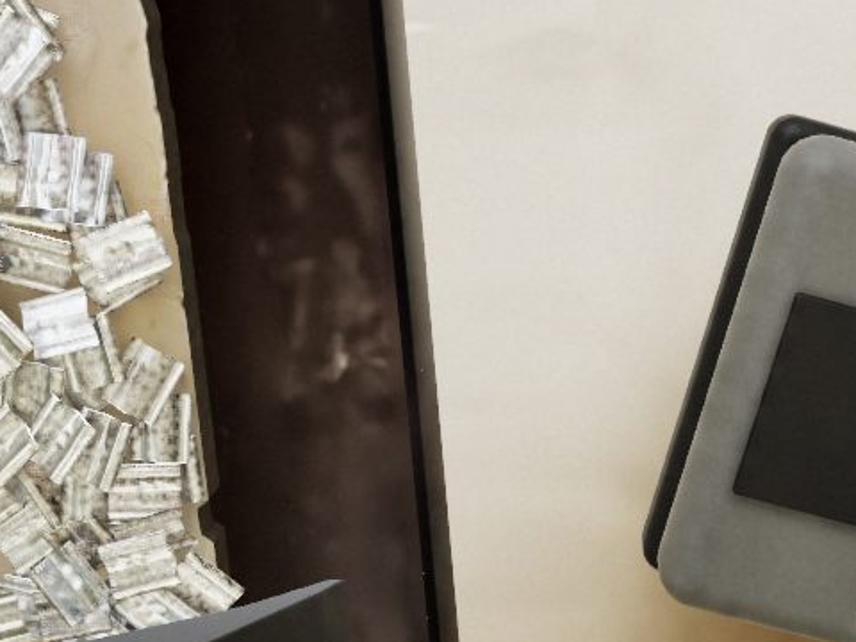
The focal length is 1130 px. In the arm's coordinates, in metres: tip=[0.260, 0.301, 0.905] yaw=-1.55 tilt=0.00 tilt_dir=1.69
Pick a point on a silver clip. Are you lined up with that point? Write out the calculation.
Silver clip: pixel (22, 57)
Spot straight below the gripper: (596, 114)
Offset right in the image ≈ -0.135 m
Offset up in the image ≈ 0.093 m
Image right, in the arm's axes = (cos(yaw), sin(yaw)) = (cos(-1.55), sin(-1.55)) = (0.021, -1.000)
Image up, in the arm's axes = (-sin(yaw), cos(yaw)) = (1.000, 0.021)
Move = offset right × image right + offset up × image up = -0.135 × (0.021, -1.000) + 0.093 × (1.000, 0.021) = (0.090, 0.137) m
New position = tip + move = (0.260, 0.301) + (0.090, 0.137) = (0.350, 0.438) m
Length of the move = √(0.090² + 0.137²) = 0.164 m
Lined up (within 0.02 m)? 0.164 ≥ 0.02, so no
